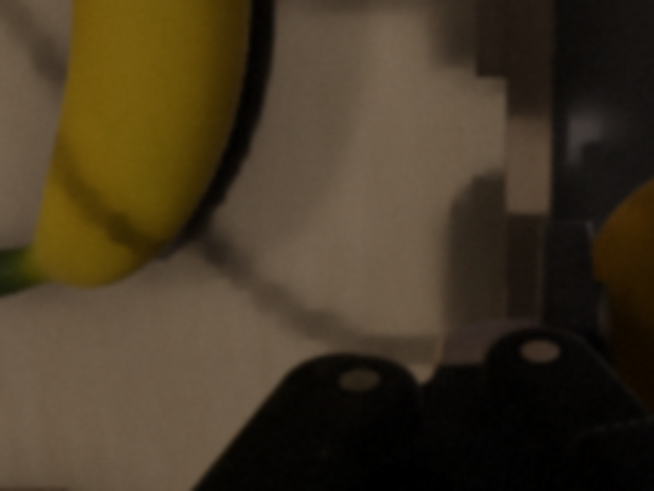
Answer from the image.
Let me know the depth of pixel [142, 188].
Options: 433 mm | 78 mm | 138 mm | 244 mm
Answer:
244 mm
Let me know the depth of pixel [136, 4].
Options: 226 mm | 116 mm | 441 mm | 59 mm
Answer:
226 mm
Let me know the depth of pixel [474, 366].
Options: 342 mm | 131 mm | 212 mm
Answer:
131 mm
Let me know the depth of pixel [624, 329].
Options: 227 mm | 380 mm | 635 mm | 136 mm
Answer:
136 mm
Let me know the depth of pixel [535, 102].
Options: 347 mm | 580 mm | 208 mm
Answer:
208 mm
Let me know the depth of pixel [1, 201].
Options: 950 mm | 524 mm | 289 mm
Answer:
289 mm
